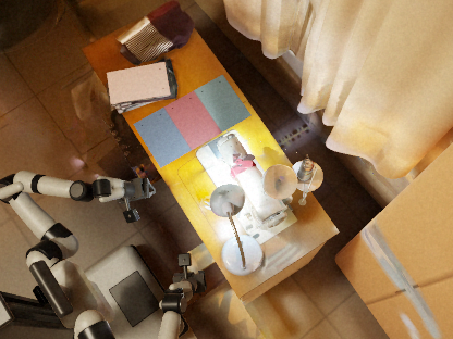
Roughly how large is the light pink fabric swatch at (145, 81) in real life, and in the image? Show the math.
Physical size ≈ 22.3 cm
Edges: (108, 87), (167, 78)
Size in the image = √((167 − 108)² + (87 − 78)²) = 60 px
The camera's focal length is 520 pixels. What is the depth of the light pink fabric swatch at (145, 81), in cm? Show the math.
Distance = focal length × physical size ÷ size in the image = 520 × 22.3 ÷ 60 = 193.3 cm
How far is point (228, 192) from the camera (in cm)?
162.6
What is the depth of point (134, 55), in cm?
205.8
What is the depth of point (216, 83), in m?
2.041
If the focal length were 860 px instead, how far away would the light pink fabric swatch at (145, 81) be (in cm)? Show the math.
Distance = focal length × physical size ÷ size in the image = 860 × 22.3 ÷ 60 = 319.6 cm
